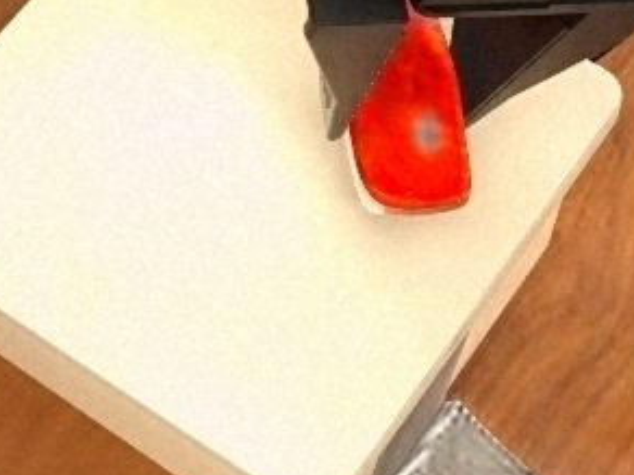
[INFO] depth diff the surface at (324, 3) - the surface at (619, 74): -23.1 cm.
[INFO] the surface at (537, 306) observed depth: 52.2 cm.
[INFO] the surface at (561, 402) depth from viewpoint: 50.9 cm.
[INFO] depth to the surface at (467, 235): 41.9 cm.
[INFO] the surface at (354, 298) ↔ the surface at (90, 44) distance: 10.5 cm.
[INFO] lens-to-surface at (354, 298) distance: 41.2 cm.
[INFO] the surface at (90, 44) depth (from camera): 44.4 cm.
